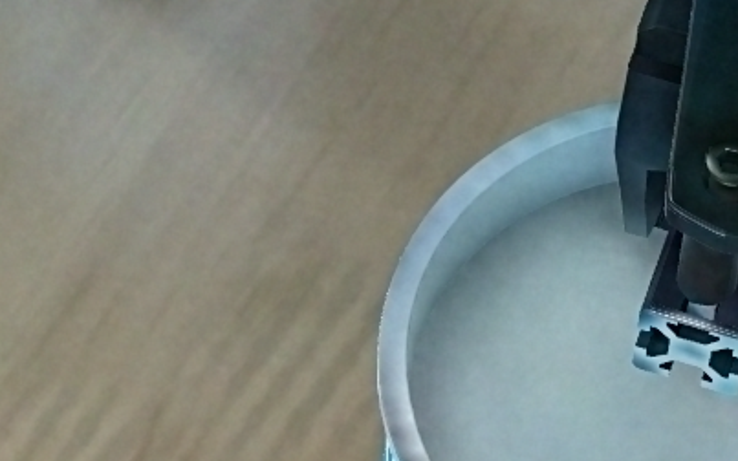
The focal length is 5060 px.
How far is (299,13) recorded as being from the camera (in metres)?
0.639

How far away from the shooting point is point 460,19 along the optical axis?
639 mm

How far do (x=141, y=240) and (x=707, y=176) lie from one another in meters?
0.172

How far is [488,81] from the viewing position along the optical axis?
2.079ft

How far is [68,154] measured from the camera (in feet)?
2.054

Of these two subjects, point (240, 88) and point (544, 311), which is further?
point (240, 88)

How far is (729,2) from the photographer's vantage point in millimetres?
471

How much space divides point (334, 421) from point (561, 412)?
86 mm

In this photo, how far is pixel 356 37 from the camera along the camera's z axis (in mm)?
637

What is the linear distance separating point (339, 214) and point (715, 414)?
0.108 m

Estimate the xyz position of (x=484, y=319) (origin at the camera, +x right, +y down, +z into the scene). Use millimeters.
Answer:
(12, 9, 528)

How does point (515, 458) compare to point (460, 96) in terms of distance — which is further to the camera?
point (460, 96)

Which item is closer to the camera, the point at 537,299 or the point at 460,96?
the point at 537,299

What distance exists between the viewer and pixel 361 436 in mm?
604

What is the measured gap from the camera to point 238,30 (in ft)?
2.091

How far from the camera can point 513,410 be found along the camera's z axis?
0.523m

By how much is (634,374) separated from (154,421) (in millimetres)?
96

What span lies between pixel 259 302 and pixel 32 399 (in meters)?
0.030

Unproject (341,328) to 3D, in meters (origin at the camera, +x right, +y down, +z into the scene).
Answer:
(-0.003, 0.012, 0.613)

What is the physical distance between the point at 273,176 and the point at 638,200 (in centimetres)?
11.7

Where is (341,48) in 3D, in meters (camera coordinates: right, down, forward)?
(-0.003, -0.023, 0.636)
